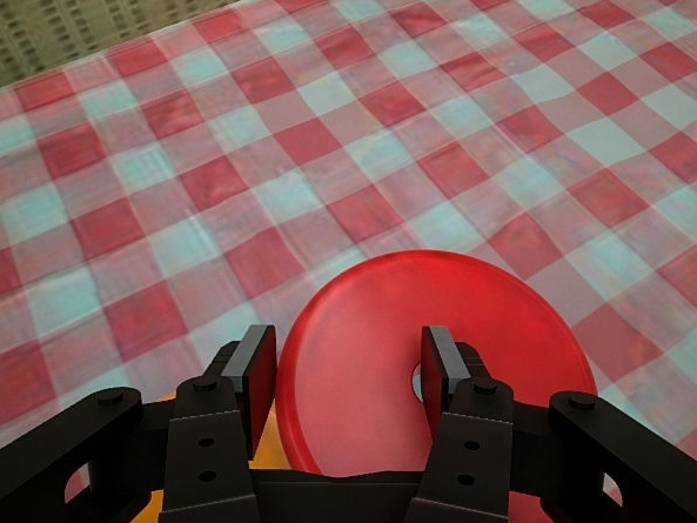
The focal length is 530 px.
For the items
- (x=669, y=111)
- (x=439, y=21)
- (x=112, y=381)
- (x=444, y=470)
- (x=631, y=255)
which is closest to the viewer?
(x=444, y=470)

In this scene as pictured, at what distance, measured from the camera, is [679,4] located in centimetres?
39.1

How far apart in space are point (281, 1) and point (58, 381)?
11.64 inches

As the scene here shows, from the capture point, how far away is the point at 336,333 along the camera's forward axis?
0.163m

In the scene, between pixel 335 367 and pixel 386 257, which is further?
pixel 386 257

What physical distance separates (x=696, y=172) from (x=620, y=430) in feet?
0.885

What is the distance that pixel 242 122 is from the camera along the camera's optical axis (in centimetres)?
32.1

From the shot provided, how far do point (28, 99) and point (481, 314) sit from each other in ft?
1.024

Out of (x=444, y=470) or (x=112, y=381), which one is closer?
(x=444, y=470)

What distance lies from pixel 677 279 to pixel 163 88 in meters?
0.313

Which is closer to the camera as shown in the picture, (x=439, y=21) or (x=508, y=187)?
(x=508, y=187)

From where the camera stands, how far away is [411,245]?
10.86 inches

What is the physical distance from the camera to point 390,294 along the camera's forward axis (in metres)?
0.171

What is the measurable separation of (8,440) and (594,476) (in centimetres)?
22.7

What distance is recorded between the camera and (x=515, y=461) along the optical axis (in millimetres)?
108

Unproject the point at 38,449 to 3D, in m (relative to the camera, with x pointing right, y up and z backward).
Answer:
(-0.054, -0.033, -0.091)

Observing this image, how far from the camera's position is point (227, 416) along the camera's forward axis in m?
0.092

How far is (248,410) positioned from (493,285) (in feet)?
0.300

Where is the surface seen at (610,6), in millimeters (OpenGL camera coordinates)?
(193, 188, -390)

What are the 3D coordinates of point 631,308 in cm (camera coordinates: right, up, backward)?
(13.8, -2.3, -25.8)

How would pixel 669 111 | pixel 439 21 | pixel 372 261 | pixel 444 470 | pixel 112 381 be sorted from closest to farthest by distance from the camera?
pixel 444 470 < pixel 372 261 < pixel 112 381 < pixel 669 111 < pixel 439 21

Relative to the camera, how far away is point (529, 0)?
15.42 inches

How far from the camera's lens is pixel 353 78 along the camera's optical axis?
34.5 centimetres
